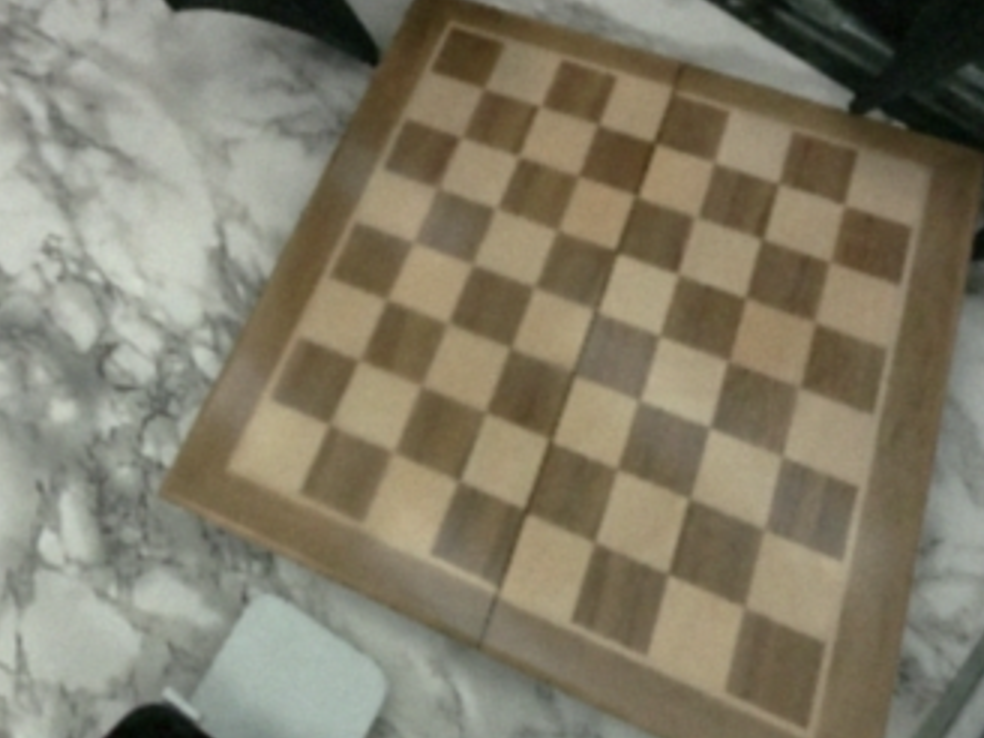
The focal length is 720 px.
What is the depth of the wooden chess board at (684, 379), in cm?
30.4
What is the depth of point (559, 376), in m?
0.310
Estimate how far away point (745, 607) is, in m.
0.276
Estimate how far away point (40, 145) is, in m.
0.400
